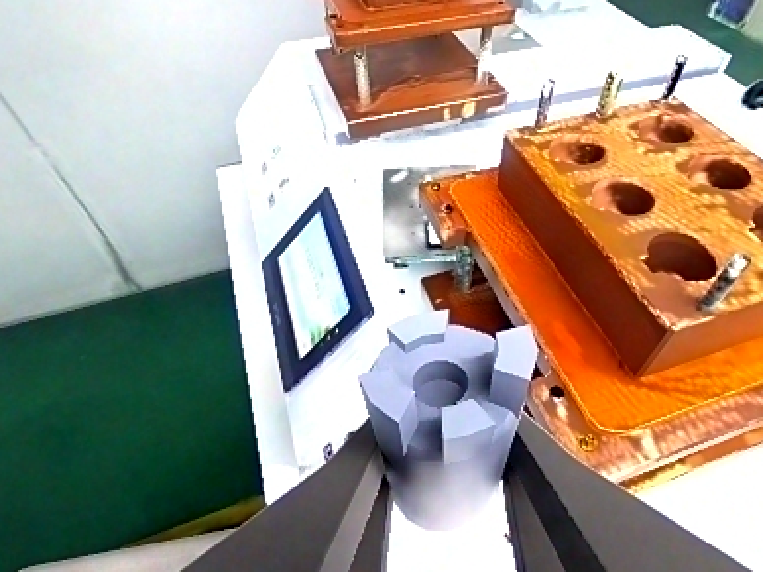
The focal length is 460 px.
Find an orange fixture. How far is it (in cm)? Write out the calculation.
Location: (415, 16)
Edges: (324, 18), (491, 33)
Span in the image = √((491 − 324)² + (33 − 18)²) = 168 px
Actual span ≈ 18.4 cm
Depth = focal length × actual span / span in the image = 460 × 18.4 / 168 = 50.4 cm
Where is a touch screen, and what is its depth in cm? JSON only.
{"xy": [325, 313], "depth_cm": 46.7}
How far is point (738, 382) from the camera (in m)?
0.200
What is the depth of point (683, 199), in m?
0.214
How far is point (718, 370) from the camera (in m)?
0.204
